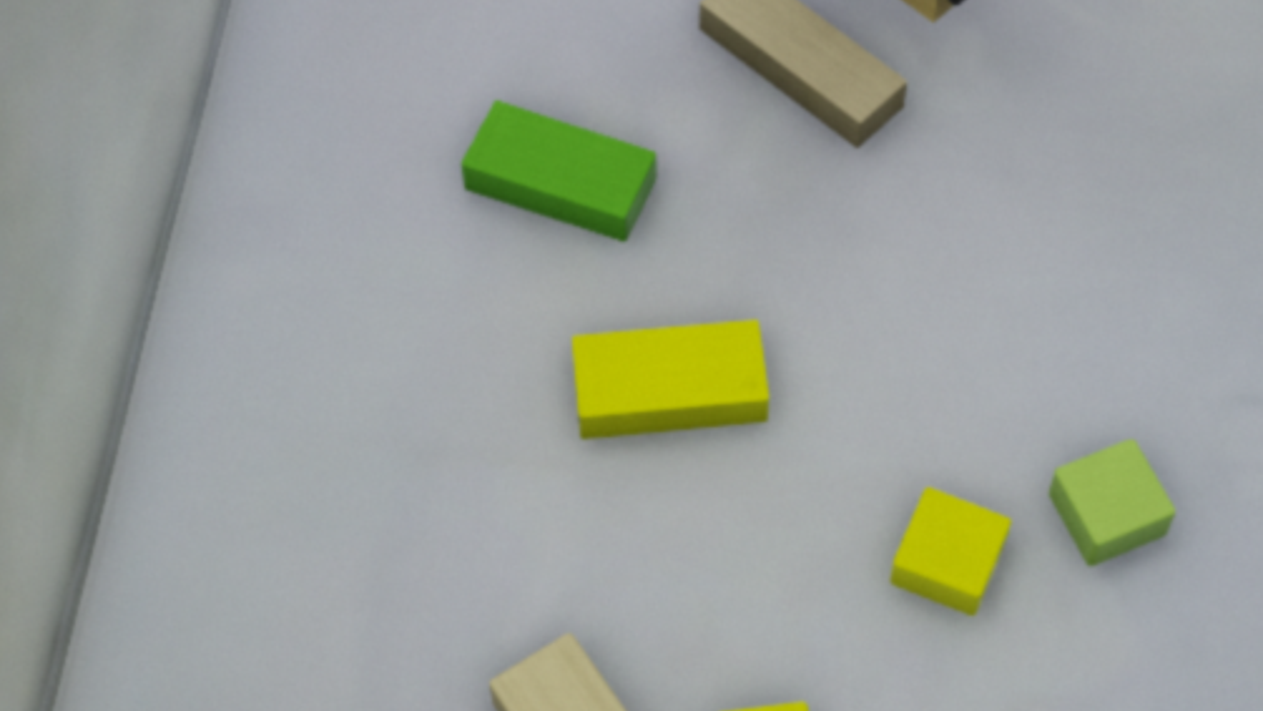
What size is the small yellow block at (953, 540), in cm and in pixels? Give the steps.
True span ~ 3.1 cm
Edges: (930, 600), (969, 502)
Span in pixels = sqrt((969 - 930)**2 + (600 - 502)**2) = 105 px
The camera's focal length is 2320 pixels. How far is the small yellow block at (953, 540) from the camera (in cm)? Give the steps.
Depth = focal length * true span / span in pixels = 2320 * 3.1 / 105 = 68.5 cm
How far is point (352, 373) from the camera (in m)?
0.71
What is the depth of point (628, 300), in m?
0.74
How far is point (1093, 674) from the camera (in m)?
0.68
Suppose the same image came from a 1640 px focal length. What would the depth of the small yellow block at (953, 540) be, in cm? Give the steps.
Depth = focal length * true span / span in pixels = 1640 * 3.1 / 105 = 48.4 cm
